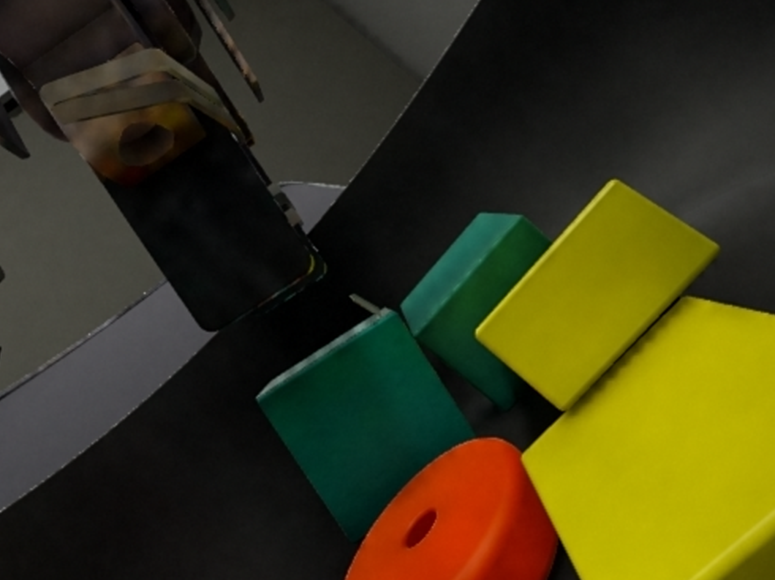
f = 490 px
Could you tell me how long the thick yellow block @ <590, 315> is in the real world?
26 millimeters
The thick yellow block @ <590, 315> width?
15 millimeters
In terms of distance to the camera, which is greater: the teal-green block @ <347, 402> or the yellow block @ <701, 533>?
the teal-green block
